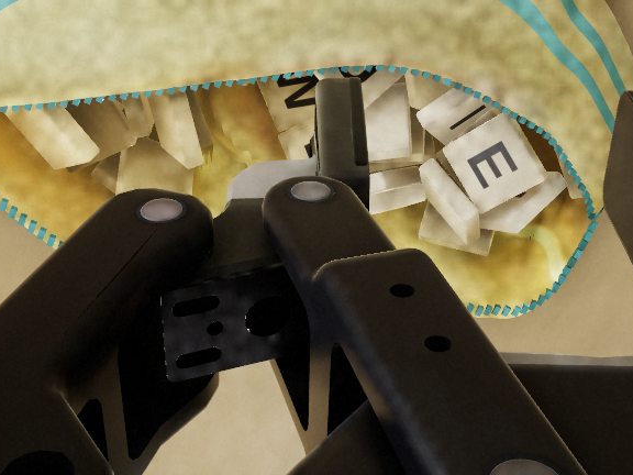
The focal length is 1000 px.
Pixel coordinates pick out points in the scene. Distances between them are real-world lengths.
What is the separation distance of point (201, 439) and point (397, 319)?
236mm

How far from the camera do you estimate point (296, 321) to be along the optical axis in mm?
126

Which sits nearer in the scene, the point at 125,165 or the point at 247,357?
the point at 247,357

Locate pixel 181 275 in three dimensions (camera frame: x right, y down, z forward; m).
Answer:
(-0.016, 0.004, 0.116)

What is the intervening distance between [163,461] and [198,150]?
0.128 m

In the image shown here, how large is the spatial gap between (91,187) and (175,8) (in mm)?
58

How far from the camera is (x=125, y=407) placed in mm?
124

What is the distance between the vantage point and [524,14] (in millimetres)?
216

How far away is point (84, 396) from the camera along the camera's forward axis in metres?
0.101

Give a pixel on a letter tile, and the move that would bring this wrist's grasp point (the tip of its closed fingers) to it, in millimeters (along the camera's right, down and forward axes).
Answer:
(461, 220), offset (8, 16, 73)

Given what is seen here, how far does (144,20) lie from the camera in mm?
214

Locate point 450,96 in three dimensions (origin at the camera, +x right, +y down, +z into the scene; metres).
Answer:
(0.032, -0.034, 0.238)

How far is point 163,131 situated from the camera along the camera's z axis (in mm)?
244

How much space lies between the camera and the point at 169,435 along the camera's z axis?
0.124 m

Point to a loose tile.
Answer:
(393, 202)

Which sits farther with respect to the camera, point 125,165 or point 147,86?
point 125,165

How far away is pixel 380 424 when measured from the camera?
0.091 meters

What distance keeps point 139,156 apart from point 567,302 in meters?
0.133

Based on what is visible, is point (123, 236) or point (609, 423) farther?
point (123, 236)
